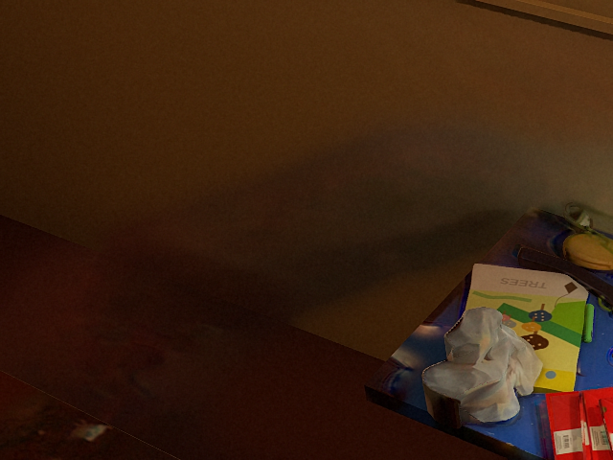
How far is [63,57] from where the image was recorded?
3.713m

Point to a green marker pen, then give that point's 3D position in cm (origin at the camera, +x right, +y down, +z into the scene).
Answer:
(585,335), at (42.2, 16.0, 287.6)

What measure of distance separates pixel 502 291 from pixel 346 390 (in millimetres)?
698

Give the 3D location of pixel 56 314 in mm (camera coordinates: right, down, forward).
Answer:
(-513, 174, 3898)

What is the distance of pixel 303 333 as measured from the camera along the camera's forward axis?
12.294ft

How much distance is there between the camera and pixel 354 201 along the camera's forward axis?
11.233 ft

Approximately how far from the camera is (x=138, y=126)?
3695 millimetres

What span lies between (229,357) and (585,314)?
997 millimetres

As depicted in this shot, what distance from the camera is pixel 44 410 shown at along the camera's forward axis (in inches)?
128.51

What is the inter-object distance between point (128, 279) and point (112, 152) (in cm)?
30.2

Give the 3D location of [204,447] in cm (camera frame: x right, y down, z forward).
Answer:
(-18.9, 40.3, 353.1)

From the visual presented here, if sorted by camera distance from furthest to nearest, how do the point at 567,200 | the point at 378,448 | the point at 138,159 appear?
the point at 138,159 → the point at 378,448 → the point at 567,200

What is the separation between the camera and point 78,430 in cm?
321.2

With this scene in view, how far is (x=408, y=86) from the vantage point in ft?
10.380

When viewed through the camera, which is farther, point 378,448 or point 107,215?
point 107,215

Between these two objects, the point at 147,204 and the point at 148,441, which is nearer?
the point at 148,441

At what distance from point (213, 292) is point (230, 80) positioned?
58.7 centimetres

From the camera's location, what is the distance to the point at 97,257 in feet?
13.228
